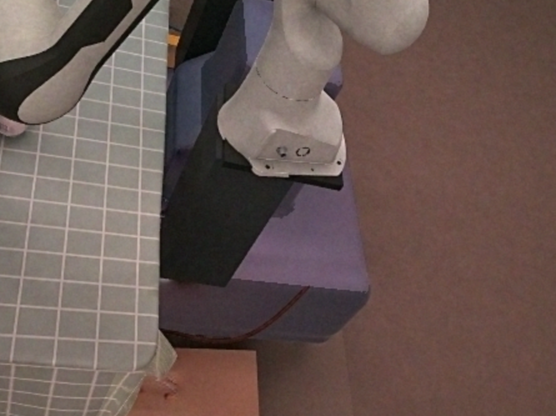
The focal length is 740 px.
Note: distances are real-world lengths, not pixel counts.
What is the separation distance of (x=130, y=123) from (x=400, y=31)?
449mm

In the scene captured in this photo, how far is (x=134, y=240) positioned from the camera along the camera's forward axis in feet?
3.37

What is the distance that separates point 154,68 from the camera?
1215 mm

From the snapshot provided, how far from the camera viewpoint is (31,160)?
103.6 cm

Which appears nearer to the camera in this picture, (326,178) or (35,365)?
(35,365)

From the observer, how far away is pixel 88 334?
932 mm

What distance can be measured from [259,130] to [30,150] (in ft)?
1.07

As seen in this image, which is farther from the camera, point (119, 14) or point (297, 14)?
point (297, 14)

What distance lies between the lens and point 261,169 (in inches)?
45.56

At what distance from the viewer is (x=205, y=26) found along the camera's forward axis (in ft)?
5.20

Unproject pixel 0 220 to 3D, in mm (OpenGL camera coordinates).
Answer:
(-356, -15, -972)

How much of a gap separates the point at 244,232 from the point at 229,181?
0.16 m

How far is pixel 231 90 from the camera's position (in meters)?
1.23

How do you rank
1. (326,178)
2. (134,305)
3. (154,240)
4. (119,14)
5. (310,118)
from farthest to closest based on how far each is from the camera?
(326,178) > (310,118) > (154,240) > (134,305) > (119,14)

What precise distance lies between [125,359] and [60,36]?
42.7cm

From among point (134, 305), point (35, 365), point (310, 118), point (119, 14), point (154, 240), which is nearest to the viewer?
point (119, 14)

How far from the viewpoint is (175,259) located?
1.41 meters

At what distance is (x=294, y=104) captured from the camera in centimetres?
108.5

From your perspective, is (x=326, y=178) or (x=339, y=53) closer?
(x=339, y=53)

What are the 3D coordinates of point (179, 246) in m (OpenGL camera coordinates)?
(-0.180, -0.070, -1.372)

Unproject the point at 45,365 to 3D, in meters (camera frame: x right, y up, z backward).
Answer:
(-0.272, -0.184, -0.899)

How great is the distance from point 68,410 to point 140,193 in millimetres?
303

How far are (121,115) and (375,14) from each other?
0.44 m
